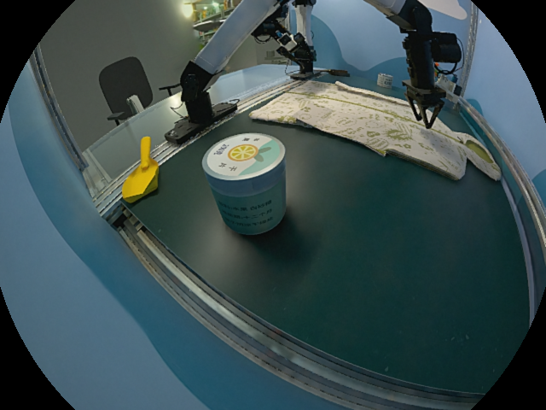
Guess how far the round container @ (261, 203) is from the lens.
around 0.184 meters
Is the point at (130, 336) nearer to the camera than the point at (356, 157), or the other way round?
the point at (130, 336)
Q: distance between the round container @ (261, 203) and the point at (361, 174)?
around 0.183 meters
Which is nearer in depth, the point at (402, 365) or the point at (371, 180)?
the point at (402, 365)
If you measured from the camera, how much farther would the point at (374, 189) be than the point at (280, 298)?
around 0.087 meters
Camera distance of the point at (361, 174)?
around 0.281 meters
